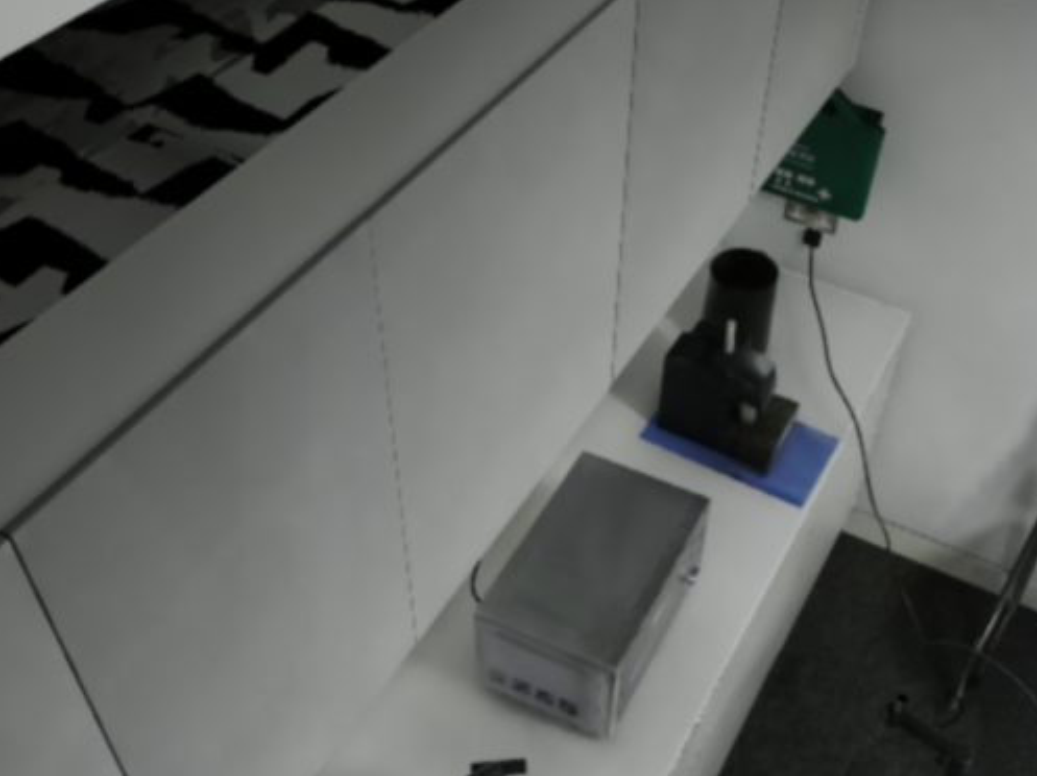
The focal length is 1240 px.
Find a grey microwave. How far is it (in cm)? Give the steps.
Position in the image: (595, 631)
Edge pixels: (526, 702), (652, 477)
Apparent span = √((652 − 526)² + (702 − 477)²) = 258 px
Physical span ≈ 49.8 cm
Depth = focal length × physical span / apparent span = 1240 × 49.8 / 258 = 239.3 cm
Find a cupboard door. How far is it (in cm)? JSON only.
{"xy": [151, 551], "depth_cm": 106.8}
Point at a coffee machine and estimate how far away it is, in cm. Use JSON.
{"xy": [708, 384], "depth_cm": 273.8}
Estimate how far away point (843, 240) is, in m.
3.21
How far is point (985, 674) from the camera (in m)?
3.58
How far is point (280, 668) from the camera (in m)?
1.37
